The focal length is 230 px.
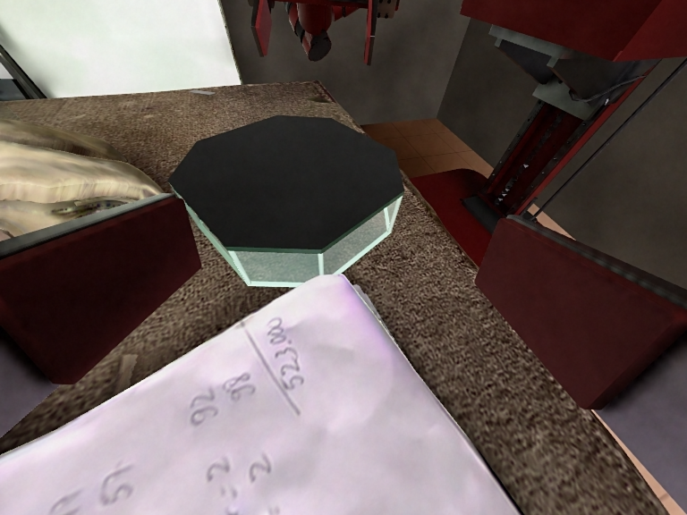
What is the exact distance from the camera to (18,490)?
0.266 feet

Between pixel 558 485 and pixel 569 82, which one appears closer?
pixel 558 485

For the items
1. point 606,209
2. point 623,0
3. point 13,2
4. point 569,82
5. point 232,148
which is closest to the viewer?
point 232,148

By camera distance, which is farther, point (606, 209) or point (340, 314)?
point (606, 209)

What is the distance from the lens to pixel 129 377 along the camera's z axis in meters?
0.11

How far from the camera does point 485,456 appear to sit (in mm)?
102

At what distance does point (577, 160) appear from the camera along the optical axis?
1.15 m

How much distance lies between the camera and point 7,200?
0.380 ft

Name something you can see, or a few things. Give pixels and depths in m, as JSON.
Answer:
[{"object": "octagonal container", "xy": [259, 189], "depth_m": 0.140}]

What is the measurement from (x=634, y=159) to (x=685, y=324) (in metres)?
1.56

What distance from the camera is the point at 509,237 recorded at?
0.206ft

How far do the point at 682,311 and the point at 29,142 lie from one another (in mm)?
244

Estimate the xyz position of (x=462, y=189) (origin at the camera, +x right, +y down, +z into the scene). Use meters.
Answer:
(0.457, -0.264, 0.882)

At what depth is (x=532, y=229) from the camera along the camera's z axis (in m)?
0.06

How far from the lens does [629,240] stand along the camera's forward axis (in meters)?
1.03

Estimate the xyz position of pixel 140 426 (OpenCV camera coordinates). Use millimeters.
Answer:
(-82, 69, 93)

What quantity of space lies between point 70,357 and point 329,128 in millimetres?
199

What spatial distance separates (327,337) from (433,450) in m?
0.06
